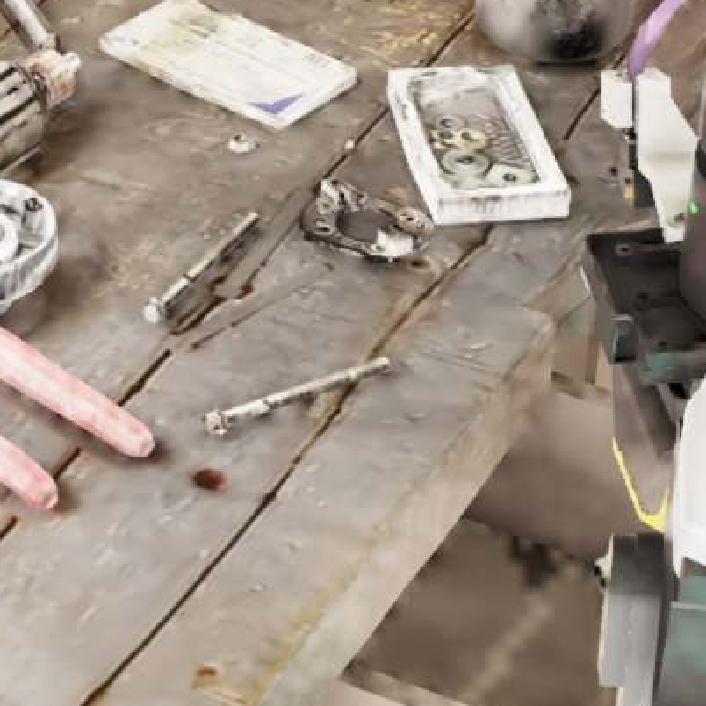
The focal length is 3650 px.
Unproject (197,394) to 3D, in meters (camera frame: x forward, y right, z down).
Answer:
(1.189, -0.051, 0.013)

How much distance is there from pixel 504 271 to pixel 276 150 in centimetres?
10.6

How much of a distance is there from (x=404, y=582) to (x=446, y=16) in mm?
301

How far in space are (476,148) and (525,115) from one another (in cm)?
2.4

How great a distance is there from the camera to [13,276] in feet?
3.91

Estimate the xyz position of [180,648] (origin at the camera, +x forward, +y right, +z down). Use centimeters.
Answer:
(108.6, -5.2, 8.8)

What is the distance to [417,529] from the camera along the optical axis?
1.16 metres

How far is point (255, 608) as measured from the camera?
3.618 feet

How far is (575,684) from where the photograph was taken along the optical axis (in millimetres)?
1257

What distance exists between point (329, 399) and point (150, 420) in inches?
2.35

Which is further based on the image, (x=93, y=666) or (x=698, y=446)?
(x=93, y=666)

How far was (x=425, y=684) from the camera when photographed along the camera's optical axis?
4.111 feet

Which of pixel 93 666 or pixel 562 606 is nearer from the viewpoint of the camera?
pixel 93 666

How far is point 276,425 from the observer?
1177mm

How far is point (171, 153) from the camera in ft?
4.28

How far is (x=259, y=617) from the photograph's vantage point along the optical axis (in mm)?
1100

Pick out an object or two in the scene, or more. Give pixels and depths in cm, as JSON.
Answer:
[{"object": "white parts tray", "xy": [513, 132], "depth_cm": 131.4}, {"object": "long bolt", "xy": [215, 425], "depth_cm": 116.6}, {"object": "round metal end cover", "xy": [6, 250], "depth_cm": 120.3}]

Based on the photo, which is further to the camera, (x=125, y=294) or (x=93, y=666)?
(x=125, y=294)
